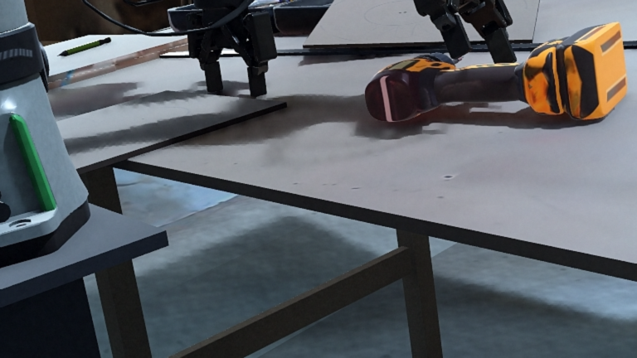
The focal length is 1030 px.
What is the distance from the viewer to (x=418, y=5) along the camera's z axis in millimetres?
960

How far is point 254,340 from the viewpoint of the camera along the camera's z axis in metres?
1.968

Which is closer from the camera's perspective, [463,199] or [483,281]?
[463,199]

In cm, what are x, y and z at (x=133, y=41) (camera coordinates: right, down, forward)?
(-33.0, -24.6, 182.9)

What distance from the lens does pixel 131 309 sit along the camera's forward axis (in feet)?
5.777

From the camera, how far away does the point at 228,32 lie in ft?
4.158

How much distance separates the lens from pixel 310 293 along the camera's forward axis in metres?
2.058

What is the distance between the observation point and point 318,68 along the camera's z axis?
1.415 m

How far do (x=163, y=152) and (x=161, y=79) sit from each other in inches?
18.29

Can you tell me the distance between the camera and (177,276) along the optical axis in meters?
2.854

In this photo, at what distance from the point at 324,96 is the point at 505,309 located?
57.80 inches

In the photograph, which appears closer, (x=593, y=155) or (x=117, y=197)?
(x=593, y=155)

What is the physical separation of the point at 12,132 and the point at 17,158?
20mm

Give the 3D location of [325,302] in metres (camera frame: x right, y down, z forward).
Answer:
(0.014, 0.250, 2.081)

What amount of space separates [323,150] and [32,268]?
13.77 inches

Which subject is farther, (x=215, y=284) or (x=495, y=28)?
(x=215, y=284)

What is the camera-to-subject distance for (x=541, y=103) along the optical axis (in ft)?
3.114
